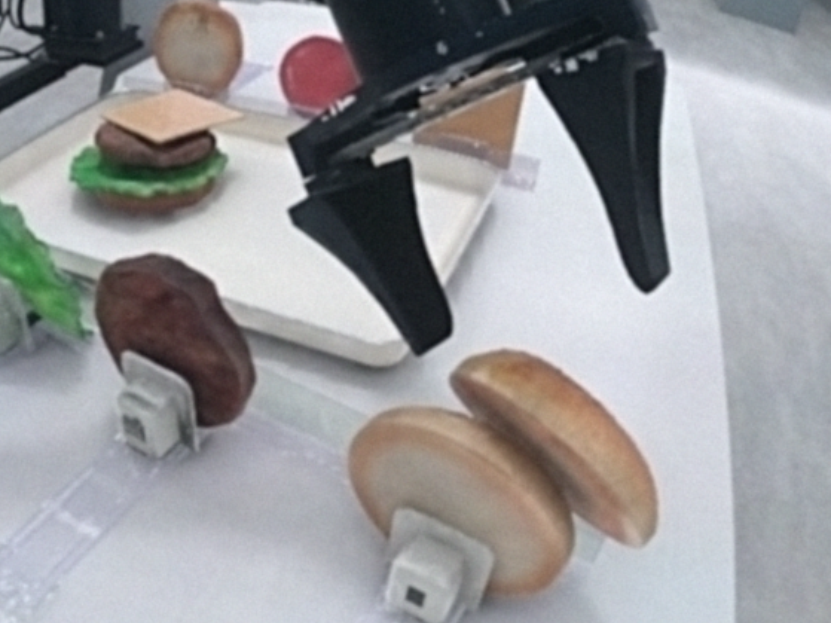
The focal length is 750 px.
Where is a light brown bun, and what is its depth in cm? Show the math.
Pixel: (467, 478)
Endpoints: (355, 435), (572, 555)
Apparent span = √((572 − 355)² + (555 − 435)²) = 248 px
Real span ≈ 9.0 cm
Depth = focal length × real span / apparent span = 750 × 9.0 / 248 = 27.2 cm
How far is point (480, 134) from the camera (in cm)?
61.0
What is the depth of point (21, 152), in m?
0.53
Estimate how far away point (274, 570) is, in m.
0.31
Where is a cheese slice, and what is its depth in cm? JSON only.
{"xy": [177, 107], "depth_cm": 54.3}
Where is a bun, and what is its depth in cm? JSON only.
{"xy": [202, 30], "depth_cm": 63.1}
